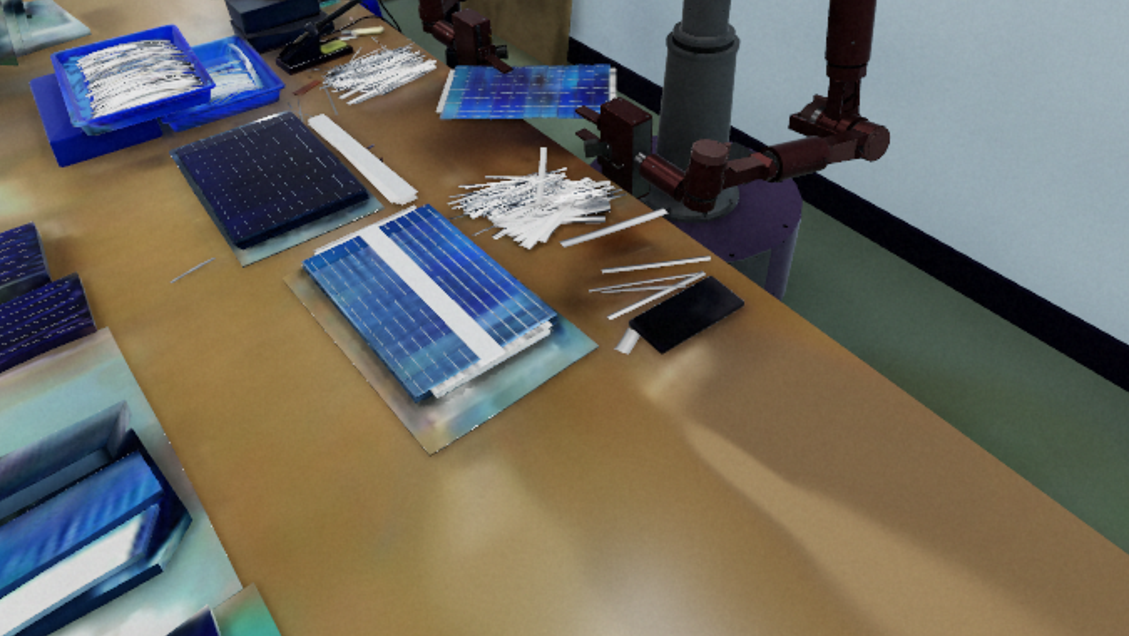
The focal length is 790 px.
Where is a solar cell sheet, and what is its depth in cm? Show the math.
Position in the image: (589, 84)
Opposite edges: (443, 91), (615, 91)
Size in pixels = 615 - 443 = 172 px
Physical size ~ 33.5 cm
Distance = focal length * physical size / size in pixels = 790 * 33.5 / 172 = 153.9 cm
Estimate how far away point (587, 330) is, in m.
1.035
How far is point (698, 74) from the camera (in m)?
1.727
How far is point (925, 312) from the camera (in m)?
2.060
